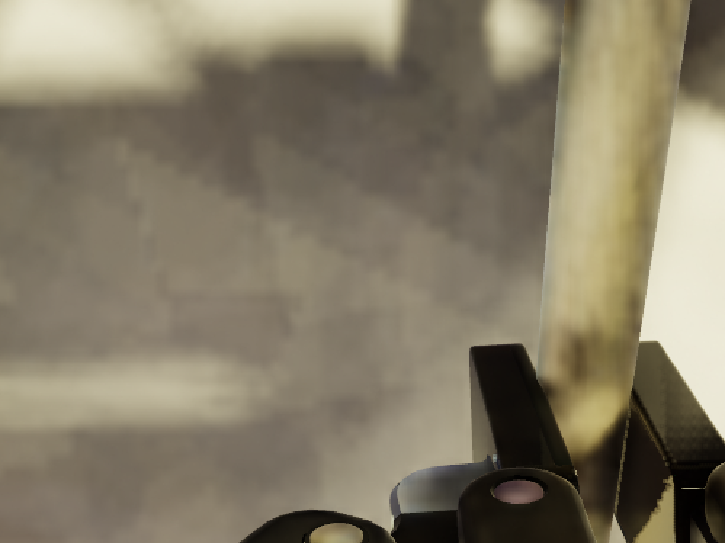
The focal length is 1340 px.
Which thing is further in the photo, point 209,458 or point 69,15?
point 209,458

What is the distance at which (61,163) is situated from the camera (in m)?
0.182

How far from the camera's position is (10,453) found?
0.710 feet

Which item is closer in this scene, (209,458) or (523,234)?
(523,234)

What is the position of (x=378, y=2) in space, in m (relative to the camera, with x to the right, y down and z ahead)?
(0.002, -0.034, 0.168)

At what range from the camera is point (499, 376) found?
158 mm

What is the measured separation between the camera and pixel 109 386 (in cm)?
20.8

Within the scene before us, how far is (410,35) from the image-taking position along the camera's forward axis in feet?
0.561

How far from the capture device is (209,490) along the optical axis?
22.3cm

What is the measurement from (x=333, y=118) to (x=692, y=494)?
2.81 inches

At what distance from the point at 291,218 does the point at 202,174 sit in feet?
0.047

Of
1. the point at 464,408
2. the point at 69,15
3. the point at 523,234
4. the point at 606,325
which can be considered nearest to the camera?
the point at 606,325

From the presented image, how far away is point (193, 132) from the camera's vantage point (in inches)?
7.05

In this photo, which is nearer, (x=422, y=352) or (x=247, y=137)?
(x=247, y=137)

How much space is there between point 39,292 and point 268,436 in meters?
0.045

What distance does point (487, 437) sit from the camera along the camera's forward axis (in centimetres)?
15.1

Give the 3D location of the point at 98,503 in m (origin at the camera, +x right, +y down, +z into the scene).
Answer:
(-0.044, 0.039, 0.224)

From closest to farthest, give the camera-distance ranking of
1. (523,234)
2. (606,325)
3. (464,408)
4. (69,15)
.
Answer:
(606,325) → (69,15) → (523,234) → (464,408)

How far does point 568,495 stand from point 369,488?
0.333ft

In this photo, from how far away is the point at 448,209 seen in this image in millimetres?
188

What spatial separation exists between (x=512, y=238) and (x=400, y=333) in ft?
0.077

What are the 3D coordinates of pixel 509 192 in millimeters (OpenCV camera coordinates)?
(20, -11, 187)

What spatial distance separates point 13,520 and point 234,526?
1.48 inches
